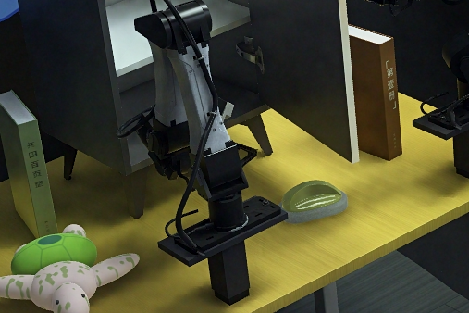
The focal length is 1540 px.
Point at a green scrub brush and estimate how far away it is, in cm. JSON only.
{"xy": [324, 198], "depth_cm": 305.5}
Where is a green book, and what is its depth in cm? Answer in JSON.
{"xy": [28, 164], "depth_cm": 300.5}
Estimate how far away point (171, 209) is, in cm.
315.1
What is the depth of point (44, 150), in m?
3.535
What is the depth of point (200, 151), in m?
2.646
